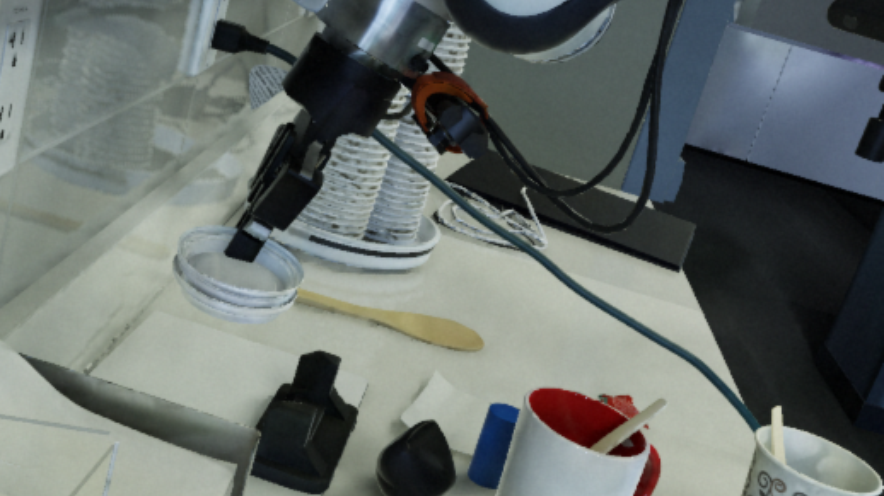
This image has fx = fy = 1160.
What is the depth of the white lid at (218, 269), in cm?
85.4
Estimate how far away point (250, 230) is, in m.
0.841
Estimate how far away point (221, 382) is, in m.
0.917
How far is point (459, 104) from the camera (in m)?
0.794
